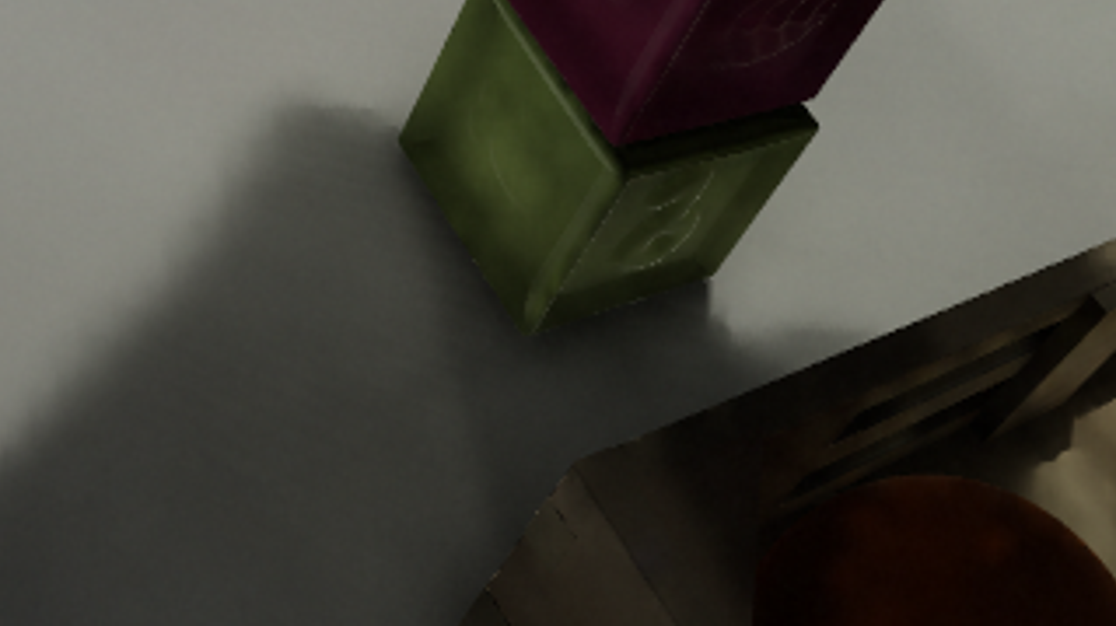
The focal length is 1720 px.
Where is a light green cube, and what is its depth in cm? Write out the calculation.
Location: (537, 208)
Endpoints: (409, 112), (731, 248)
Apparent span = √((731 - 409)² + (248 - 112)²) = 350 px
Actual span ≈ 7.4 cm
Depth = focal length × actual span / apparent span = 1720 × 7.4 / 350 = 36.4 cm
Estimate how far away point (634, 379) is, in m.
0.349
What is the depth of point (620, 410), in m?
0.342
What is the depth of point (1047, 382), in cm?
36.1
